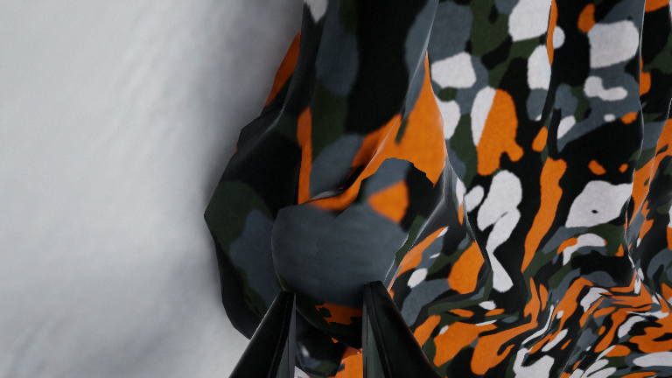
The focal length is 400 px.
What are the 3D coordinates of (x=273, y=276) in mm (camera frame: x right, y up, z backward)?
(-14, -19, -86)

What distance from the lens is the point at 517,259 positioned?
0.168 meters

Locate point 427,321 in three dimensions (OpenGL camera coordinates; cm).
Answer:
(3.5, -5.1, -15.3)

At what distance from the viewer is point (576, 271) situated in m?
0.210

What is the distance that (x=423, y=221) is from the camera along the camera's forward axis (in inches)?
3.19

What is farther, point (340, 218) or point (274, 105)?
point (274, 105)

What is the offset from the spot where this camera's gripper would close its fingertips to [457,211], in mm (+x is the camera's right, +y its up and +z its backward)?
(35, 24, -33)

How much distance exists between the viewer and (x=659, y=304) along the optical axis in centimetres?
26.7

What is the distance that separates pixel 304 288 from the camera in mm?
75

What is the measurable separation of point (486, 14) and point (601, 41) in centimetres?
5.5

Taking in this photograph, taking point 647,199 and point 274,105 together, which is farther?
point 647,199

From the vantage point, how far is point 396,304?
0.130 meters

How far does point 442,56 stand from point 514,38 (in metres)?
0.025

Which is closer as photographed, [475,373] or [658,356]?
[475,373]

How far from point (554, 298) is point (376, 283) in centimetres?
17.6

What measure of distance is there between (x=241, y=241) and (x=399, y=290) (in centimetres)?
5.6

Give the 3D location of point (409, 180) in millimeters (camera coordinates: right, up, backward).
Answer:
(13, 2, -72)

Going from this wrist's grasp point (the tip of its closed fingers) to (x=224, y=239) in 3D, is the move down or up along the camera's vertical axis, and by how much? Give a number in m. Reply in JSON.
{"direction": "up", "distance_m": 0.018}

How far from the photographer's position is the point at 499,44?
130mm

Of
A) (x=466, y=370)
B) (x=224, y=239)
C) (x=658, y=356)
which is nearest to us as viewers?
(x=224, y=239)

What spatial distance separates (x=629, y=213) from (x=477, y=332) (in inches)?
4.56

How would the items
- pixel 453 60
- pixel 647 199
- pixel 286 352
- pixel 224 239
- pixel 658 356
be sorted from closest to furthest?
pixel 286 352 → pixel 224 239 → pixel 453 60 → pixel 647 199 → pixel 658 356

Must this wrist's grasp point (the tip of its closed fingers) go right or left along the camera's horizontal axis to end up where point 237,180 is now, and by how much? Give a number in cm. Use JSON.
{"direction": "left", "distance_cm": 2.1}

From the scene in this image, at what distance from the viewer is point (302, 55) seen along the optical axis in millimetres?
75

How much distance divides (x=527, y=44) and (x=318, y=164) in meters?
0.103

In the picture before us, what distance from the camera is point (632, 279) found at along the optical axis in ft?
0.708

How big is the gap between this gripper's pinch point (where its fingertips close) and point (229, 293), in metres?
0.036
